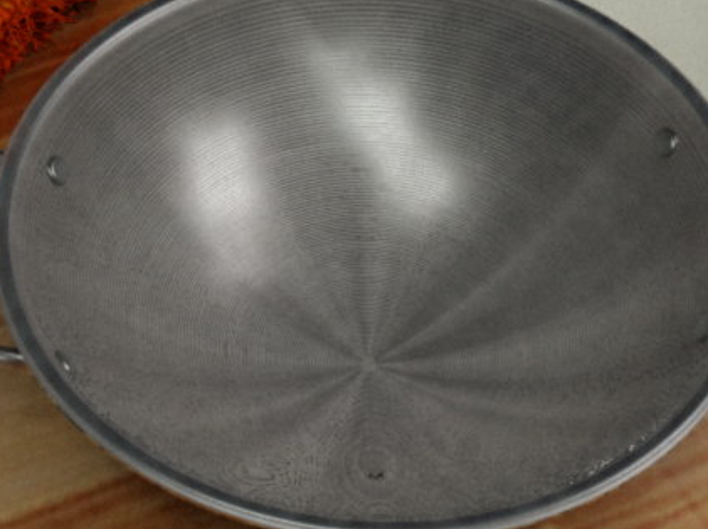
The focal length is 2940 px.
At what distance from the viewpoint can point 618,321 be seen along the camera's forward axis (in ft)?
1.308

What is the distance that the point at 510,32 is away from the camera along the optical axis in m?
0.415

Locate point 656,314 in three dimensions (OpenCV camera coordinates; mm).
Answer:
(41, 7, 394)

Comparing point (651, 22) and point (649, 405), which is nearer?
point (649, 405)

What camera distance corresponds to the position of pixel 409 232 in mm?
417

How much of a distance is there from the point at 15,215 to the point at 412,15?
2.72 inches

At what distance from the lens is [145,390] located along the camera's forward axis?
15.26 inches

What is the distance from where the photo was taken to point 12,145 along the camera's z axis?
38.9 cm

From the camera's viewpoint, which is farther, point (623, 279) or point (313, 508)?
point (623, 279)

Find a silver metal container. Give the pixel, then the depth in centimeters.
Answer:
[461, 323], 41.0 centimeters

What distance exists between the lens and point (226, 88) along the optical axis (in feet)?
1.360

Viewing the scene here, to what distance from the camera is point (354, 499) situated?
1.251ft

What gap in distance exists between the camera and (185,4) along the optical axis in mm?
409

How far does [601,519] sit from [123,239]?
0.075 metres

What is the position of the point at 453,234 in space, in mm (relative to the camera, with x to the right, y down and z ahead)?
(14, -4, 416)

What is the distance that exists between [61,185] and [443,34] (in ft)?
0.200

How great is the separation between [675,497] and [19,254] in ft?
0.309

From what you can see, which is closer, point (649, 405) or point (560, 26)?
point (649, 405)
